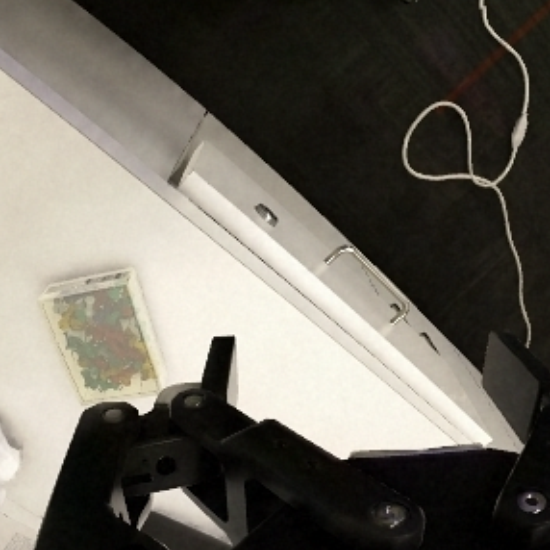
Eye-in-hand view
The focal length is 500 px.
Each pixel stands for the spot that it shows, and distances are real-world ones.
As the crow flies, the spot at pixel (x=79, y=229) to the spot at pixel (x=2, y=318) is 99 mm.
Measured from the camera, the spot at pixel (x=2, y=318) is 339 mm away.
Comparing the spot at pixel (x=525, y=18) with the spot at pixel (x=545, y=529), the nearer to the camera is the spot at pixel (x=545, y=529).
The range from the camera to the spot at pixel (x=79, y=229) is 317 mm.
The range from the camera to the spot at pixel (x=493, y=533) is 72 mm.
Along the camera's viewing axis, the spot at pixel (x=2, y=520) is 435 mm out.
